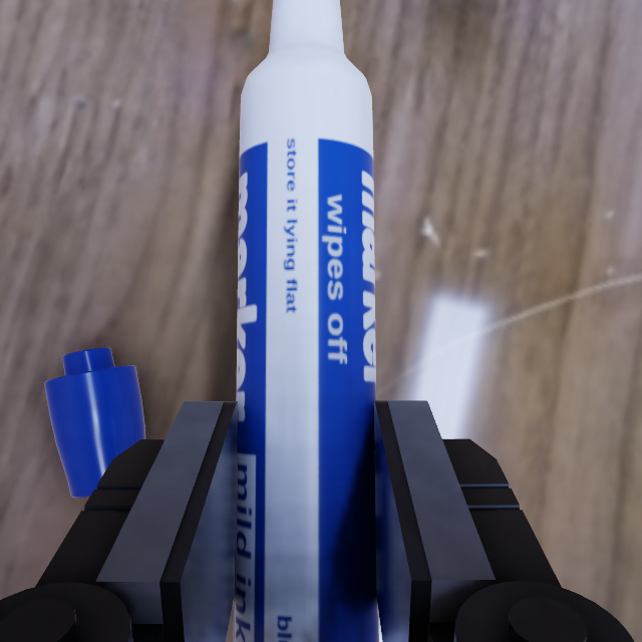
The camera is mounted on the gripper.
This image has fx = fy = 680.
farther item, the spot at (389,430) vs the spot at (34,233)	The spot at (34,233)
the spot at (1,356) distance to camera	0.150 meters
the spot at (203,520) vs the spot at (505,360) farther	The spot at (505,360)
the spot at (203,520) / the spot at (505,360) distance	0.102 meters
depth of the spot at (110,163)	0.156 meters
lens-to-spot at (223,9) distance	0.161 meters
Distance (the spot at (34,233), the spot at (110,163))	0.023 meters
Distance (the spot at (389,430), the spot at (223,9))	0.123 meters
